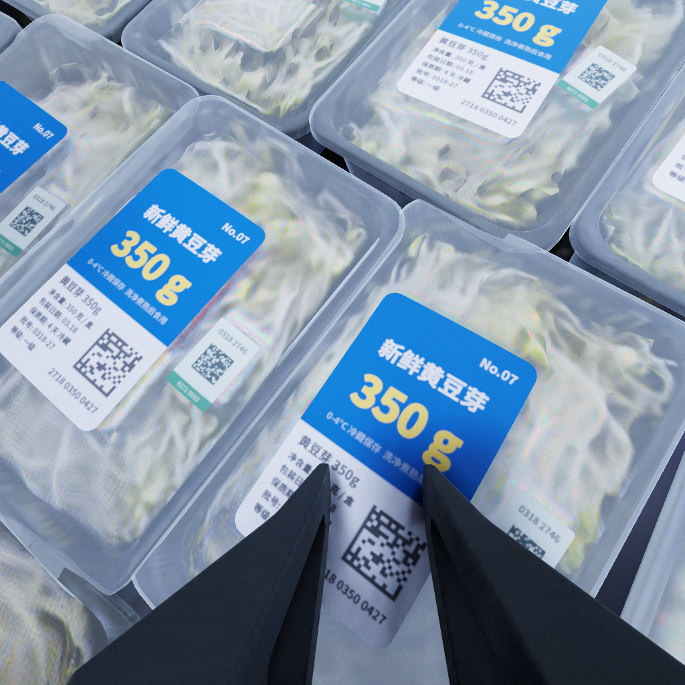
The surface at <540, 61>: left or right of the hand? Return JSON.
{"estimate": "right"}
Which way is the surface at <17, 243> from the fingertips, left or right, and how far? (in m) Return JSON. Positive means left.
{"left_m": 0.154}
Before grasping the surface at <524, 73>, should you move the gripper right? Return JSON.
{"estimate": true}
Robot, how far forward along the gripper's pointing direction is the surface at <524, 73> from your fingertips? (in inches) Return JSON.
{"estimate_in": 4.2}
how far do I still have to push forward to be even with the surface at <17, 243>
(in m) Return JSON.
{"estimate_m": 0.059}
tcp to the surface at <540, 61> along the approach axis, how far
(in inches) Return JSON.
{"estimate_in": 4.3}
